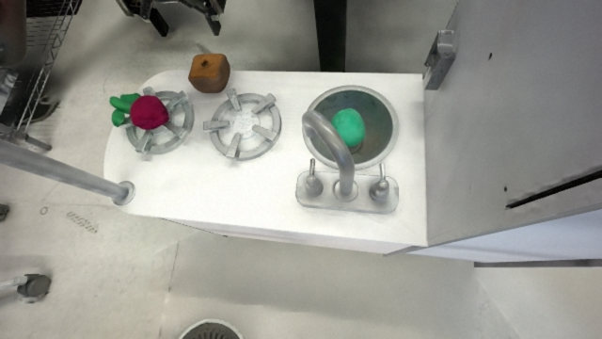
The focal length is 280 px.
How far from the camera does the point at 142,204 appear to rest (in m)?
0.489

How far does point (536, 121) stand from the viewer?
19.1cm

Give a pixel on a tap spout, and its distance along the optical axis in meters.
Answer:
(345,160), 0.315 meters

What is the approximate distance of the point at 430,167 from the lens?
0.424m

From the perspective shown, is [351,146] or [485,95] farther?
[351,146]

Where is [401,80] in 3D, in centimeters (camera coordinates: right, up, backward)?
(18.1, 16.0, -50.6)

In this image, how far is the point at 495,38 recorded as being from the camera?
25.5cm

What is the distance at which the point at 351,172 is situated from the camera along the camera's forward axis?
33.2 cm

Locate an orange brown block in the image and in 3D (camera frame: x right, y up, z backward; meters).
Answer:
(205, 70), at (-0.171, 0.177, -0.502)

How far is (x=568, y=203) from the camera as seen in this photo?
15.9 cm

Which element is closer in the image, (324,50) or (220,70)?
(220,70)

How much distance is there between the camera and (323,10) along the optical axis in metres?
0.698

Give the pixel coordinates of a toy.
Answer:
[148, 111]

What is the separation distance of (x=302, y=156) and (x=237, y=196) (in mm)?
128

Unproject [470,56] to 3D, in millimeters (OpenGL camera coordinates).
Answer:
(185, 122, -305)

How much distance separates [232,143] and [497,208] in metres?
0.379

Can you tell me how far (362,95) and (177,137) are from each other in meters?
0.347

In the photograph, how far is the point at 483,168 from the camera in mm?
259

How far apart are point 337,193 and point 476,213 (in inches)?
7.79

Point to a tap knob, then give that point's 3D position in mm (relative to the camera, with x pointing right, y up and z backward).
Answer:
[381,191], at (113, -31, -393)

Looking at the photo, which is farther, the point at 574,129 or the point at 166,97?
the point at 166,97
